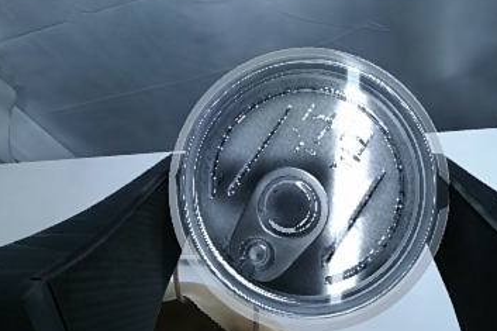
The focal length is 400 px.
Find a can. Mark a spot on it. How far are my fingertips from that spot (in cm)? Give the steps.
Where the fingertips would meet: pixel (306, 176), depth ~ 12.7 cm
Can: pixel (321, 138), depth ~ 10.4 cm
Ahead = object depth - fingertip depth = 10.4 - 12.7 = -2.3 cm
Right of the fingertips ~ 0.3 cm
Down from the fingertips ~ -1.4 cm
Distance = sqrt(ahead**2 + right**2 + down**2) = sqrt((-2.3)**2 + 0.3**2 + (-1.4)**2) = 2.7 cm
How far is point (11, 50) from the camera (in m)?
1.027
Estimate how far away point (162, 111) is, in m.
1.194
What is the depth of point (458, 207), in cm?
9.6
